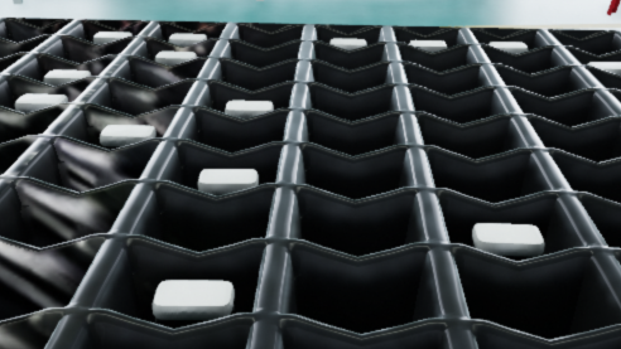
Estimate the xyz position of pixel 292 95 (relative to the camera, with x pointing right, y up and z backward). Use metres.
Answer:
(-0.007, 0.029, -0.293)

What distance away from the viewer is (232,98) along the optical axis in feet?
1.00

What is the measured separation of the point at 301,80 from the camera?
306 millimetres

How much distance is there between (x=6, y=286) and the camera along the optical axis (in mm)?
191

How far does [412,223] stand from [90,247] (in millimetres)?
83

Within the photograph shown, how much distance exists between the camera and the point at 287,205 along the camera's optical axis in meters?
0.20

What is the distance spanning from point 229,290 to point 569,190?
10.0 cm

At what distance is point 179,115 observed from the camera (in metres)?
0.27

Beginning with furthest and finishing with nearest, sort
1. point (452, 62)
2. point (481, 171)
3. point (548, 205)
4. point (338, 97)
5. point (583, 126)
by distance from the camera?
point (452, 62) → point (338, 97) → point (583, 126) → point (481, 171) → point (548, 205)

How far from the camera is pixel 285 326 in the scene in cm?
15.8

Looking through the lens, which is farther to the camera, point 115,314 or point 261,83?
point 261,83

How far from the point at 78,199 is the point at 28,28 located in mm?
207

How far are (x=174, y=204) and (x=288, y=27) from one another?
195mm

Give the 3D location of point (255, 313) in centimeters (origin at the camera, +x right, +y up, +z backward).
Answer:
(-1.1, -2.8, -16.0)

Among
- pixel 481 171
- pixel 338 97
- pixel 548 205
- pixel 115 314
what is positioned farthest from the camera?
pixel 338 97

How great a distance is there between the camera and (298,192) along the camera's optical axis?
216 mm

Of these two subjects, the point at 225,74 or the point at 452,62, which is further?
the point at 452,62

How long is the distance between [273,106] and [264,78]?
43mm

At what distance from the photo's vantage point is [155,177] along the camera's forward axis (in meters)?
0.22

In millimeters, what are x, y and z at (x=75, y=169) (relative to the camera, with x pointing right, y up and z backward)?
(-73, 2, -248)

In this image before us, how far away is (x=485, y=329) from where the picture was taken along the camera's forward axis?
0.16m

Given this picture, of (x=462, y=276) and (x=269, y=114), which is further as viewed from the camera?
(x=269, y=114)

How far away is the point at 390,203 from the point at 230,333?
0.07m
